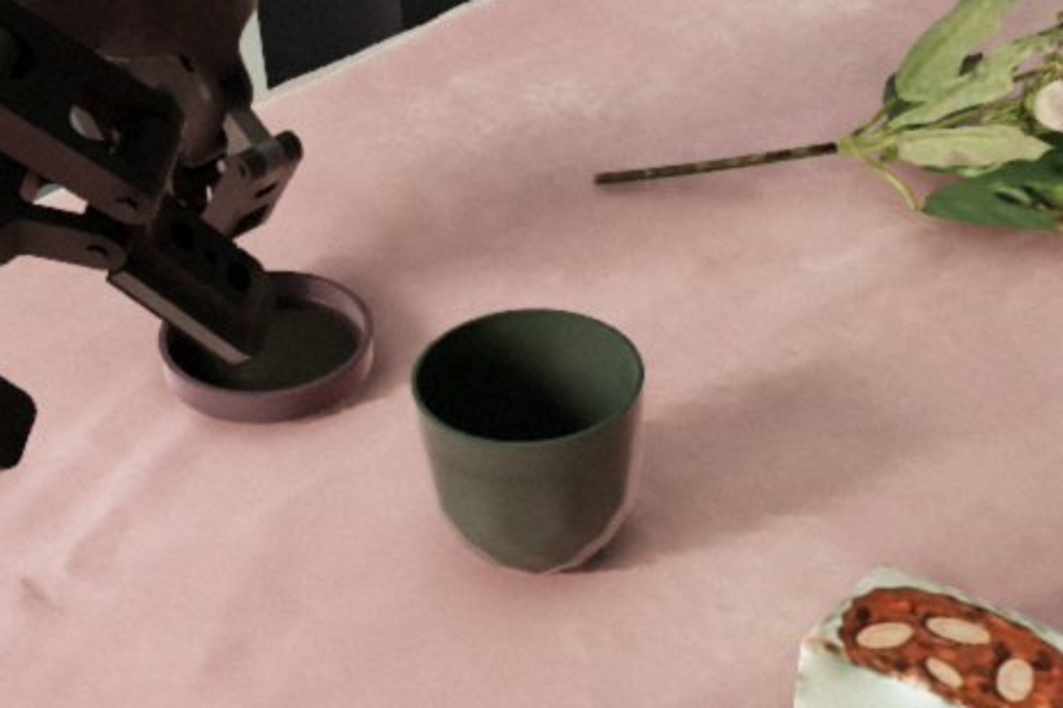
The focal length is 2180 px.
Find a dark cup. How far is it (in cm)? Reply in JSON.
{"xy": [507, 431], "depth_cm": 77.2}
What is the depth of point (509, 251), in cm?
90.7
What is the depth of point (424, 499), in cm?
78.0
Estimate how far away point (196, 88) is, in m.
0.776
